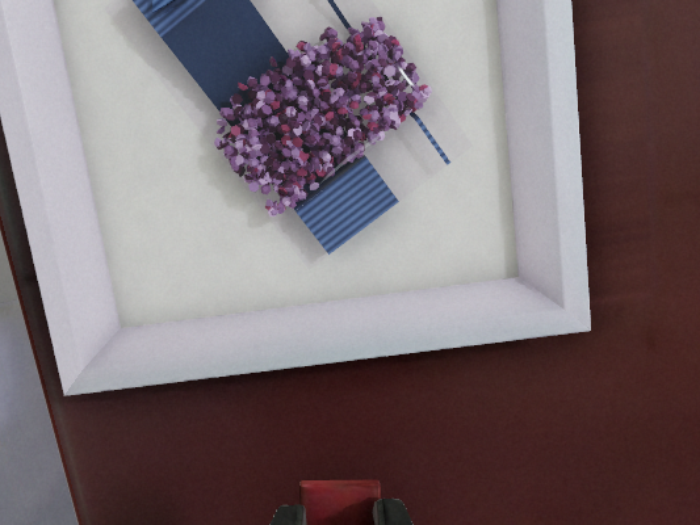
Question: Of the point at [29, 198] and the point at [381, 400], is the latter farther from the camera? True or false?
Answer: True

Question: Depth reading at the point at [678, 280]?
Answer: Approx. 143 millimeters

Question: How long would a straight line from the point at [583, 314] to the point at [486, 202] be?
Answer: Approx. 37 millimeters

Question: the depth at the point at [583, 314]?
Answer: Approx. 129 millimeters

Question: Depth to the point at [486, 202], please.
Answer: Approx. 134 millimeters

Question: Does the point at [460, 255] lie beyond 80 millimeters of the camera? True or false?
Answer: True

